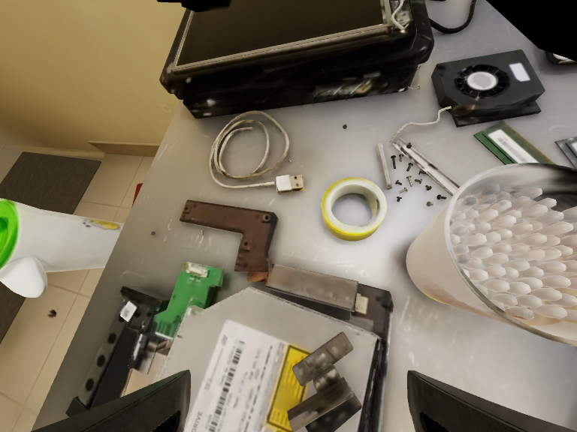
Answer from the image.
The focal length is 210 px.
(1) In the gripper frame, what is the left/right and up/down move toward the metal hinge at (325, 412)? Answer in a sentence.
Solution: It's 1.8 centimeters right and 4.6 centimeters down in the gripper's frame.
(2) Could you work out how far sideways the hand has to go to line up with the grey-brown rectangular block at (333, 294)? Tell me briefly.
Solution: Looks like 2.7 centimeters right.
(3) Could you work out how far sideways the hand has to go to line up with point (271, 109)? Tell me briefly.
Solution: Looks like 2.3 centimeters left.
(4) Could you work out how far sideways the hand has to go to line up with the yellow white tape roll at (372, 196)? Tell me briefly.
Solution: Looks like 6.3 centimeters right.
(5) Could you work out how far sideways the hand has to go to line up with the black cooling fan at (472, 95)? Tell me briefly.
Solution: Looks like 16.3 centimeters right.
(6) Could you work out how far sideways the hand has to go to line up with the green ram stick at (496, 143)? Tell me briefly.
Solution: Looks like 17.0 centimeters right.
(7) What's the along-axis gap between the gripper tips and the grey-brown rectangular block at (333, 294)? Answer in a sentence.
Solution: That'd be 6.2 centimeters.
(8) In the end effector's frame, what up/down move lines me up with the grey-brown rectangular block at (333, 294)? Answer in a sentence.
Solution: The up/down move of the end effector in its own frame that lines it up with the grey-brown rectangular block at (333, 294) is 1.5 centimeters up.
